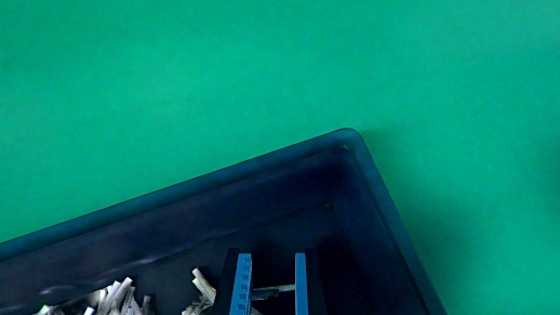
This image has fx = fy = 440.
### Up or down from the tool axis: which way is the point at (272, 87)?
Up.

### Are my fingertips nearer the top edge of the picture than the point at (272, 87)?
No.

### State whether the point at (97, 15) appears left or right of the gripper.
Left.

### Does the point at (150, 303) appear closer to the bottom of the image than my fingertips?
Yes.

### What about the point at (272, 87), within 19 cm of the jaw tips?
Yes.

